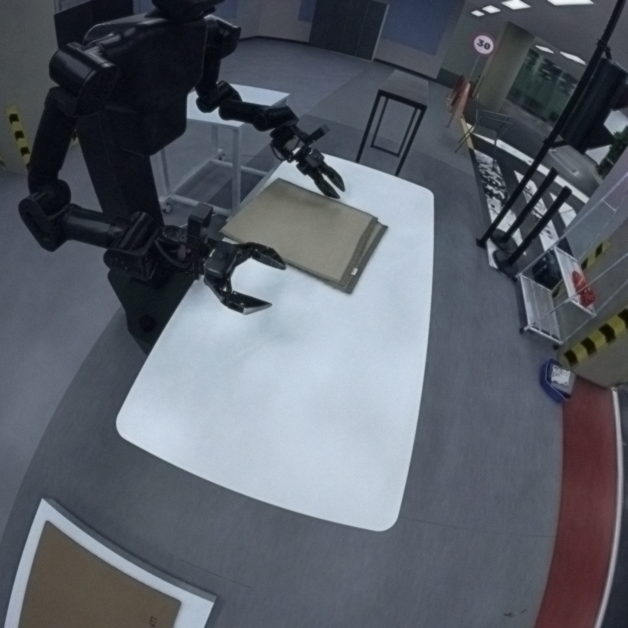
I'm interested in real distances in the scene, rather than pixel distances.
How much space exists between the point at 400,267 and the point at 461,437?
43.33 inches

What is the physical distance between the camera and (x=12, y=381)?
1108 millimetres

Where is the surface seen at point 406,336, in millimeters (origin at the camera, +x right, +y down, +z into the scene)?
(229, 55, 743)

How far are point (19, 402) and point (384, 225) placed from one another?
1928mm

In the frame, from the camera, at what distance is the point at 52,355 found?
1.254 metres

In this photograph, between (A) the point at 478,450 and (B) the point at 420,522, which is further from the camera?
(A) the point at 478,450

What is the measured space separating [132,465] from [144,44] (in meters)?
1.465

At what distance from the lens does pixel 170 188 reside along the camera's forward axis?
6.188 feet

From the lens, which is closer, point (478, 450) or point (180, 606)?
point (180, 606)

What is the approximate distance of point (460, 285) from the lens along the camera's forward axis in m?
2.024

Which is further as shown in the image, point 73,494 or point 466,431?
point 466,431

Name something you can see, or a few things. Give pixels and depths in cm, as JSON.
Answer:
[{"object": "blue bin", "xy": [544, 371], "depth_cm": 168.7}, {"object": "rack", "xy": [548, 314], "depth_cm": 166.9}, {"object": "white box", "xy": [181, 591], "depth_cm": 78.1}]

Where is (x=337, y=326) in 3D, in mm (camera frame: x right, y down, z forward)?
(56, 29, 727)

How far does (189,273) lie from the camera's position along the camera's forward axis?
0.609 metres

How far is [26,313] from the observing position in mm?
1330

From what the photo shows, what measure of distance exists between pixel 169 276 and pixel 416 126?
174.7 centimetres

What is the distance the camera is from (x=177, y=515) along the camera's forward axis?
1.026m

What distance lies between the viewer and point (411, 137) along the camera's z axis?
1782 mm
